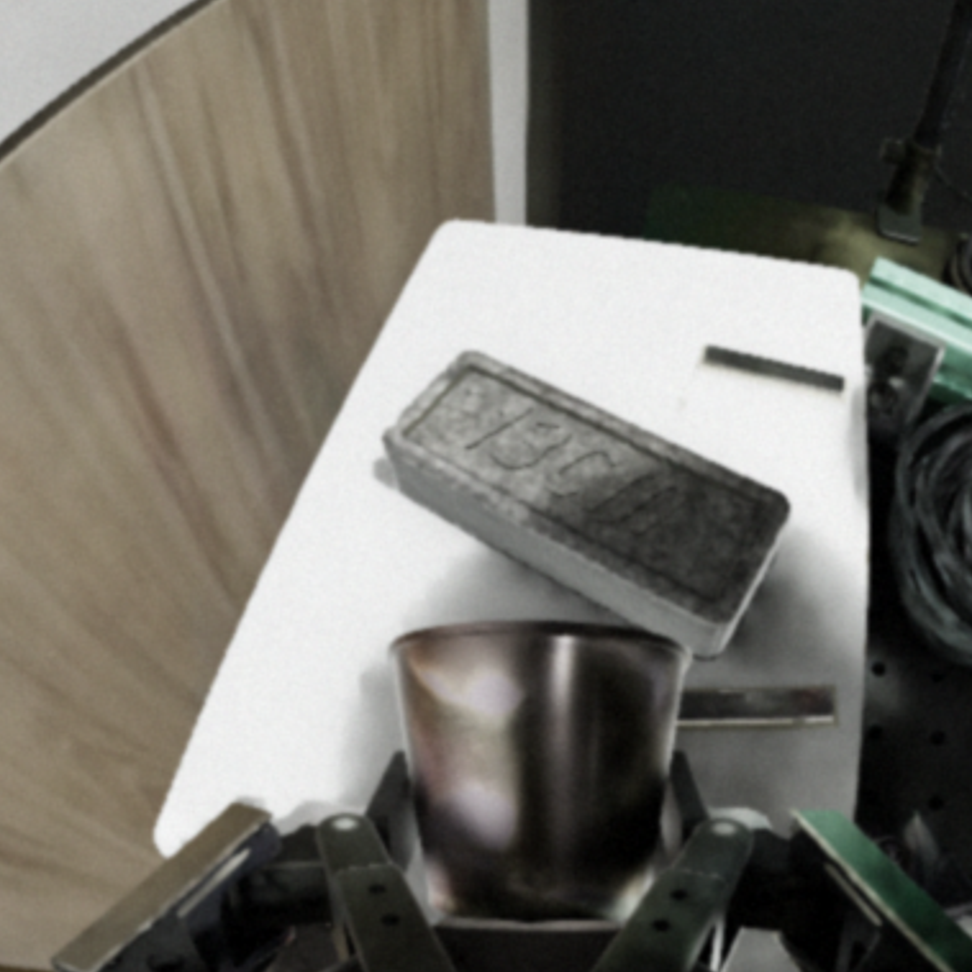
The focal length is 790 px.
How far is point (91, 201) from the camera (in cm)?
33.3
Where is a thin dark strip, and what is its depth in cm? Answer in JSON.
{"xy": [824, 711], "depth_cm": 20.9}
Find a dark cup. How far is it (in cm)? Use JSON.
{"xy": [496, 714], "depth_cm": 14.6}
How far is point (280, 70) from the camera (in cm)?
46.0
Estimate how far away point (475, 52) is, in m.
0.774
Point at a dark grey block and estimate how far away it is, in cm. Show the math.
Pixel: (647, 516)
Edges: (538, 574), (620, 418)
Size in the image = sqrt((620 - 538)**2 + (574 - 418)**2) = 176 px
Actual size ~ 5.6 cm
Depth = focal length * actual size / size in the image = 790 * 5.6 / 176 = 25.1 cm
